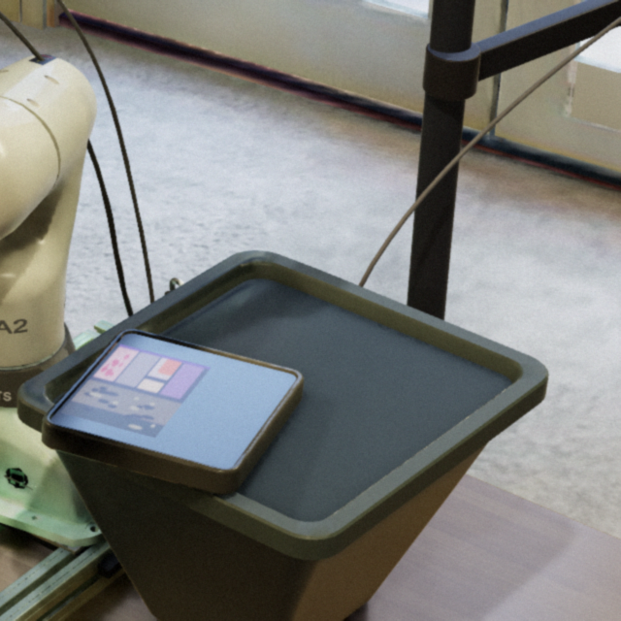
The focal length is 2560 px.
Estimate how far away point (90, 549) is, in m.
2.351
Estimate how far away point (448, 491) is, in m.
2.270
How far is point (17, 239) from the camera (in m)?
2.321
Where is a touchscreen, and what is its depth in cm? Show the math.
Location: (168, 434)
Opposite edges: (73, 382), (275, 437)
Apparent size = √((275 - 73)² + (437 - 382)²) = 209 px
Real size ≈ 17.7 cm
Distance from the camera = focal length × real size / apparent size = 2560 × 17.7 / 209 = 216.8 cm
